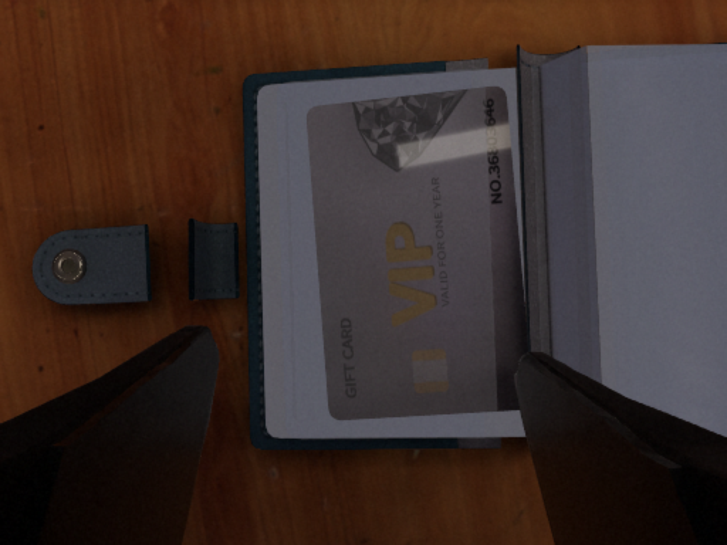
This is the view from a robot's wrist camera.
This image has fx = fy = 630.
As the crow flies, the spot at pixel [449, 65] to the silver card near [499, 185] is 4cm.
The estimated depth of the spot at pixel [199, 328] from the camera is 14cm.
The silver card near [499, 185] lies at roughly 17cm from the camera.
Seen from the camera, the spot at pixel [442, 54] lies at a depth of 18cm.
